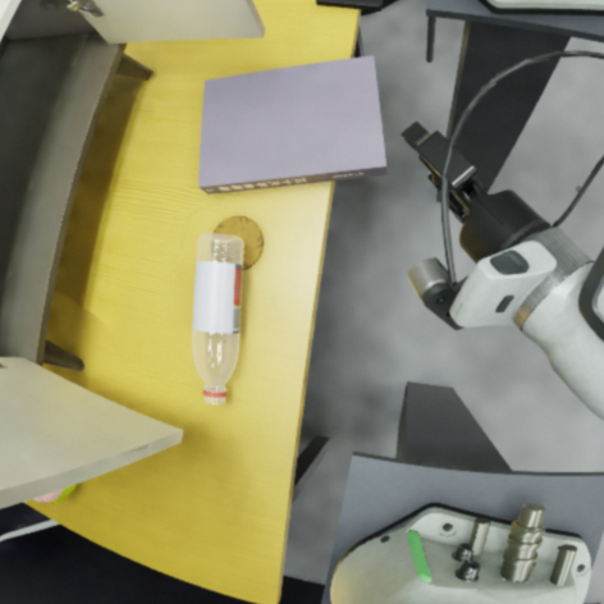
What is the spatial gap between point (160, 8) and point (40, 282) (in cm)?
38.8

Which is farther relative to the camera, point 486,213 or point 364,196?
point 364,196

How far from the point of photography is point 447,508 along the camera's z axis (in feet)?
1.148

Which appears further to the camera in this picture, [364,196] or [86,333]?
[364,196]

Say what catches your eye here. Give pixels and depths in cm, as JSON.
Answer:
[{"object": "clear plastic bottle", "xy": [219, 262], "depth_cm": 56.6}, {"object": "purple book", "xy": [251, 127], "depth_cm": 59.8}]

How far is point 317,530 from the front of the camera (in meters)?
1.324

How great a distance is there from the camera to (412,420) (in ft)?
2.503

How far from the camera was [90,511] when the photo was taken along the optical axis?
2.191ft

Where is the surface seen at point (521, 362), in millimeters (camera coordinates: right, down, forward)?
(615, 205, 1216)

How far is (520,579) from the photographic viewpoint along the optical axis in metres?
0.274

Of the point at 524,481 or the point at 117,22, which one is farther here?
the point at 117,22

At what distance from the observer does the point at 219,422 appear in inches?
24.58

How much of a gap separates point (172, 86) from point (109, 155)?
157mm

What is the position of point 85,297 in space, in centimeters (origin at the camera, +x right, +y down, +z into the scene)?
(-34.6, 1.2, 68.4)

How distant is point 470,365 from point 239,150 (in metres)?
0.946

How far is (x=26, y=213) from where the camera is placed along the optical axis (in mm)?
568

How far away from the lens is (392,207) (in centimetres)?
131.9

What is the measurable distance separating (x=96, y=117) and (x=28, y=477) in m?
0.486
